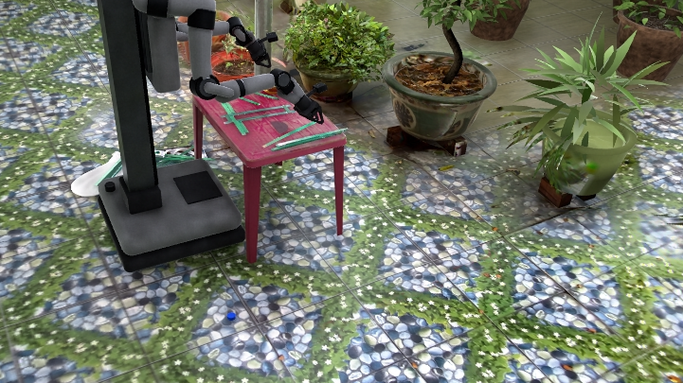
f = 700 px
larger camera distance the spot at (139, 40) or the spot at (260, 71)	the spot at (260, 71)
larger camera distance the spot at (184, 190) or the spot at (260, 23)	the spot at (260, 23)
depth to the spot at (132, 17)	2.32 m
